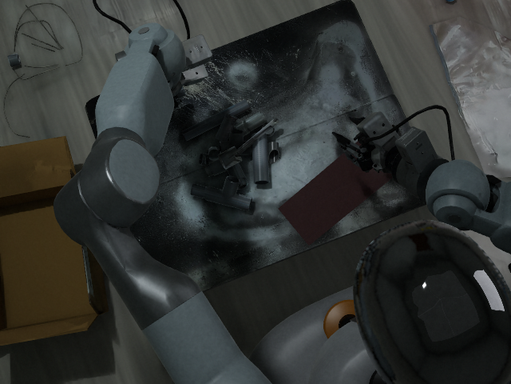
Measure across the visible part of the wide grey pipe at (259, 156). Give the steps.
True span ≈ 9.0 cm
Edges: (259, 138), (261, 184)
Span in the image = √((261 − 259)² + (184 − 138)²) = 46 px
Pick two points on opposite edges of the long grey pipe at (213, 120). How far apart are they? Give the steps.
True span ≈ 14.4 cm
Edges: (183, 136), (248, 103)
Span in the image = √((248 − 183)² + (136 − 103)²) = 73 px
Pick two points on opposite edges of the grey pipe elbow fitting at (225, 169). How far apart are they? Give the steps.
True span ≈ 7.6 cm
Edges: (209, 163), (245, 178)
Span in the image = √((245 − 209)² + (178 − 163)²) = 39 px
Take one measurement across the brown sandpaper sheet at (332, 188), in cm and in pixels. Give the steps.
True span ≈ 9.8 cm
Edges: (319, 172), (351, 211)
Span in the image = √((351 − 319)² + (211 − 172)²) = 50 px
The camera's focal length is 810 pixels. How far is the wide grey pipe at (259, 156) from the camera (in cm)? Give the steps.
Depth = focal length × true span / span in the image = 810 × 9.0 / 46 = 158.5 cm
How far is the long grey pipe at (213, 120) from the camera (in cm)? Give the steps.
Depth = focal length × true span / span in the image = 810 × 14.4 / 73 = 159.8 cm
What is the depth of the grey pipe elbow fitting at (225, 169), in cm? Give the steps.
Depth = focal length × true span / span in the image = 810 × 7.6 / 39 = 157.8 cm
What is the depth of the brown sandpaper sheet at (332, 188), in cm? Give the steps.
Depth = focal length × true span / span in the image = 810 × 9.8 / 50 = 158.8 cm
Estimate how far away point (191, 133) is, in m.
1.603
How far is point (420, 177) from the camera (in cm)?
125.4
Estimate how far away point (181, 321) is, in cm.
95.6
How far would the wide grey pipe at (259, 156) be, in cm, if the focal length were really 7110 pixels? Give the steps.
Depth = focal length × true span / span in the image = 7110 × 9.0 / 46 = 1391.1 cm
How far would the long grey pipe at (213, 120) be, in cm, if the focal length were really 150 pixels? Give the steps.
Depth = focal length × true span / span in the image = 150 × 14.4 / 73 = 29.6 cm
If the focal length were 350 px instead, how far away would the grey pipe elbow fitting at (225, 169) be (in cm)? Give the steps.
Depth = focal length × true span / span in the image = 350 × 7.6 / 39 = 68.2 cm
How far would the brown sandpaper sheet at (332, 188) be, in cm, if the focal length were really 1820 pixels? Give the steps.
Depth = focal length × true span / span in the image = 1820 × 9.8 / 50 = 356.7 cm
